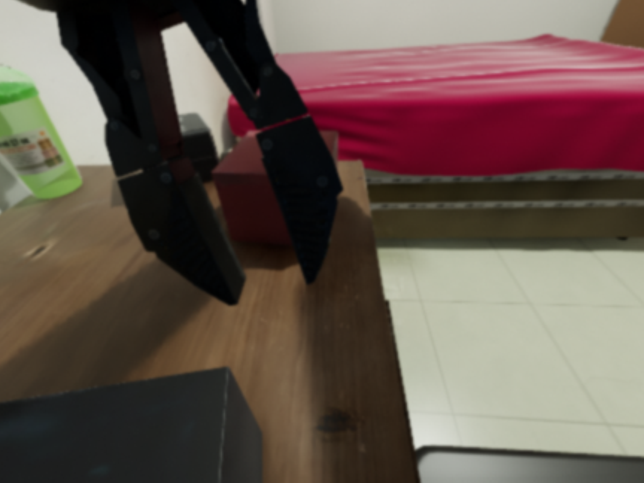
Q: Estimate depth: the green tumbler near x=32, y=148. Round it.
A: 36cm
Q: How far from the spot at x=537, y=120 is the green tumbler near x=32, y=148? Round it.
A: 135cm
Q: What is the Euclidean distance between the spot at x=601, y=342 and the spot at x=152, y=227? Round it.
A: 145cm
